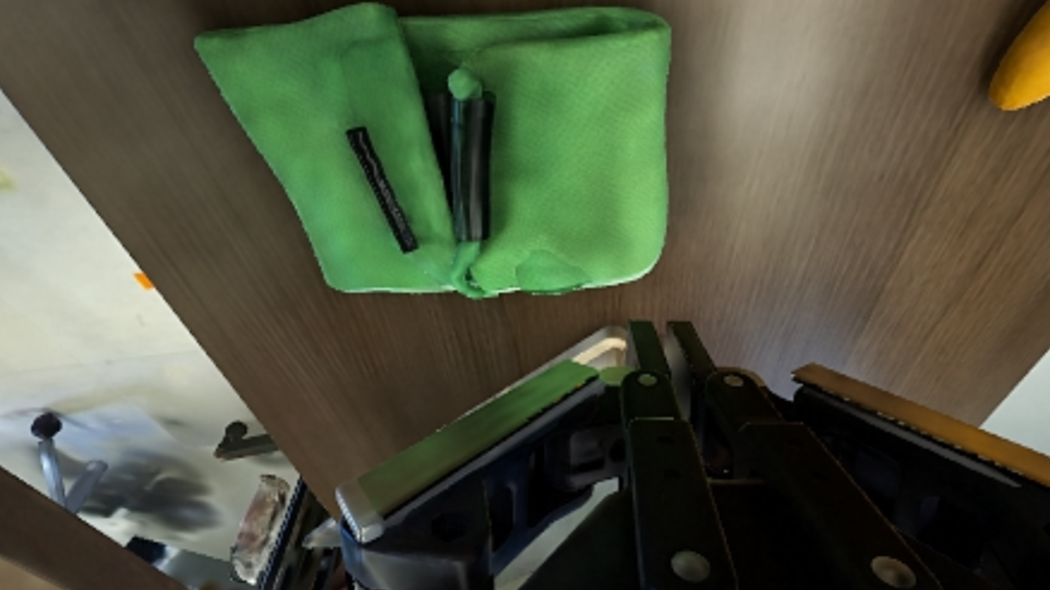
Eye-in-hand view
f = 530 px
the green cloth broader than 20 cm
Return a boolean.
False
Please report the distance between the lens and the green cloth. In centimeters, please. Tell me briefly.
About 17.4 cm from the camera.
